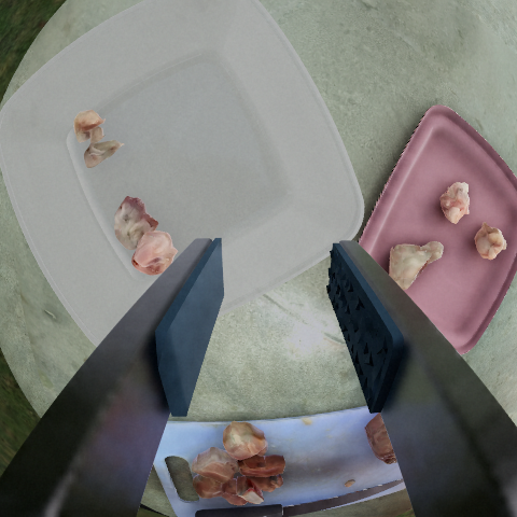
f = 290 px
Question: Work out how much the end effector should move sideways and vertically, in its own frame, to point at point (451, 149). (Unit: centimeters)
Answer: It's 14.5 cm right and 5.2 cm up.

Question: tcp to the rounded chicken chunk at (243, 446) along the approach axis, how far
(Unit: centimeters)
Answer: Looks like 5.2 cm.

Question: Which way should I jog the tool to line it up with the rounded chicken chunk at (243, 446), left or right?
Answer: Left!

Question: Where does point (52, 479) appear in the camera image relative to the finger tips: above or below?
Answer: Point (52, 479) appears below the finger tips in the camera image.

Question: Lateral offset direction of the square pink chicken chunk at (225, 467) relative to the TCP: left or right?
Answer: I'd say left.

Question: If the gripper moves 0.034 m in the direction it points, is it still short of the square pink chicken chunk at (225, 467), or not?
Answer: yes

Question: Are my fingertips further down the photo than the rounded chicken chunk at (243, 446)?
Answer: No.

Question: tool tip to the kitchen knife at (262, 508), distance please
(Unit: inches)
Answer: My estimate: 12.6 in.

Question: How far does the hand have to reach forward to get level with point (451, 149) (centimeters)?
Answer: Something like 12.8 cm.

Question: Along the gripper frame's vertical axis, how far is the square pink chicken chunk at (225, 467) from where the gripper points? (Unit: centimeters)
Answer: The gripper should go 21.8 cm down.

